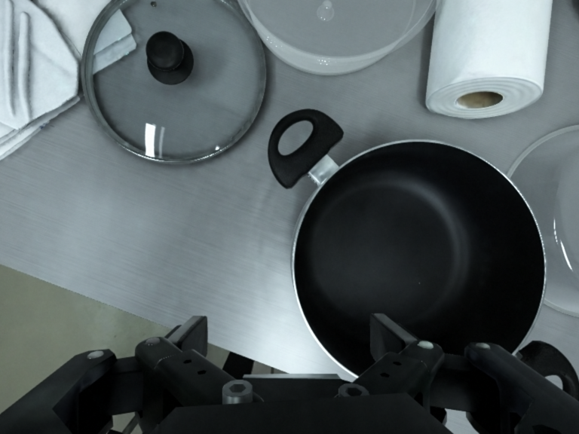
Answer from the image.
Q1. Between pixel x=529, y=246 and pixel x=154, y=166, which is at greater depth? Tell me briefly.
A1. Farther: pixel x=154, y=166

Q2. Give the depth of pixel x=108, y=234 relative to the camera. Report lengths in centimeters. Answer in a sentence.
A2. I'd estimate 37 centimeters.

Q3. Say the depth of pixel x=143, y=226. Report lengths in centimeters. Tell me briefly.
A3. About 38 centimeters.

Q4. Which object has the greater depth, pixel x=55, y=341 or pixel x=422, y=268? Tell me briefly.
A4. Probably pixel x=55, y=341.

Q5. Let me know the depth of pixel x=343, y=268. Report lengths in centimeters. Tell me briefly.
A5. 37 centimeters from the camera.

